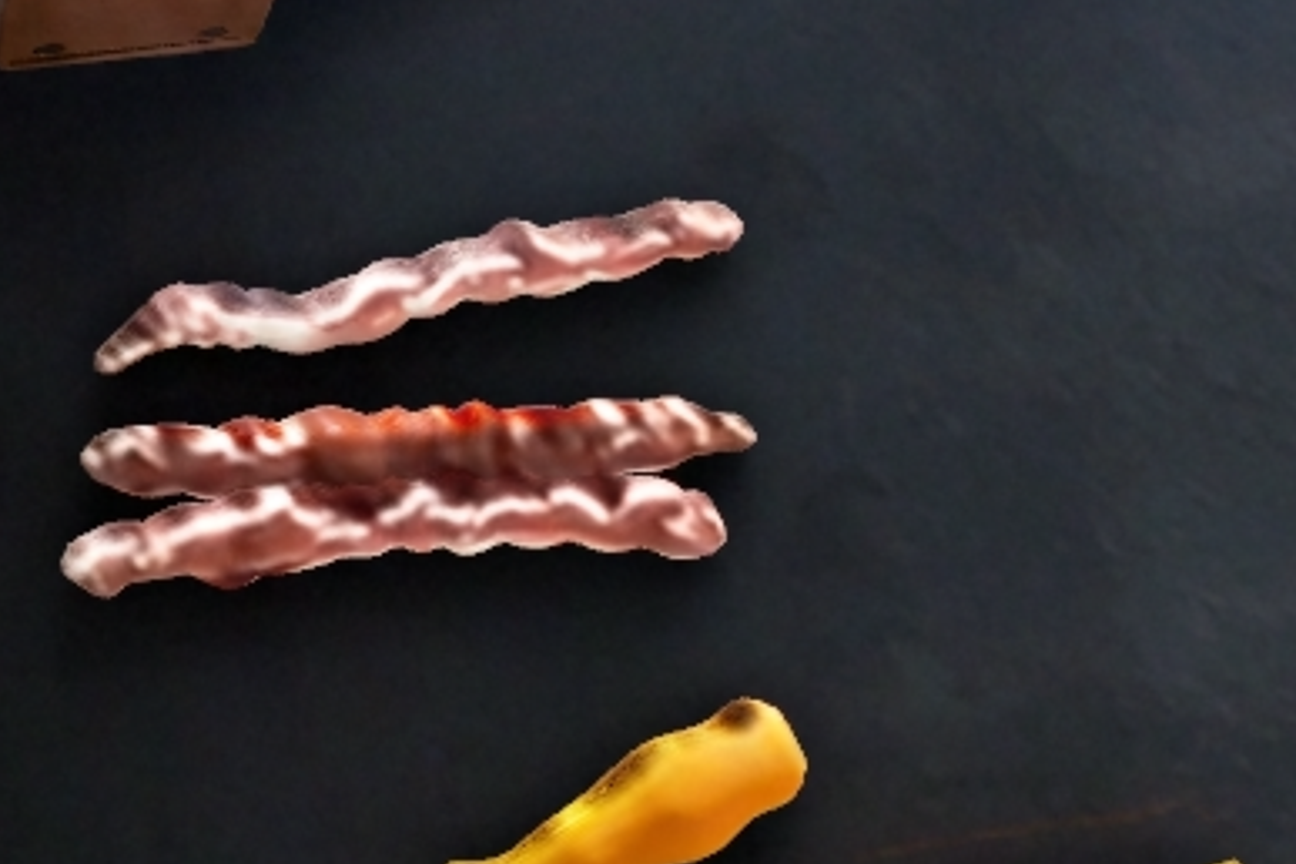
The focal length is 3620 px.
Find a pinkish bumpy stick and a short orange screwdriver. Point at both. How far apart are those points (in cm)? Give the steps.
Pinkish bumpy stick: pixel (239, 544), depth ≈ 72.0 cm
Short orange screwdriver: pixel (654, 828), depth ≈ 70.3 cm
Offset across the image ≈ 9.8 cm
Depth offset = 72.0 - 70.3 = 1.7 cm
Total distance = sqrt(offset across the image^2 + depth offset^2) = sqrt(9.8^2 + 1.7^2) = 9.9 cm
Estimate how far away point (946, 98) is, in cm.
75.2
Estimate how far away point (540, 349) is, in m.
0.74
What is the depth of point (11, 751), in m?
0.73
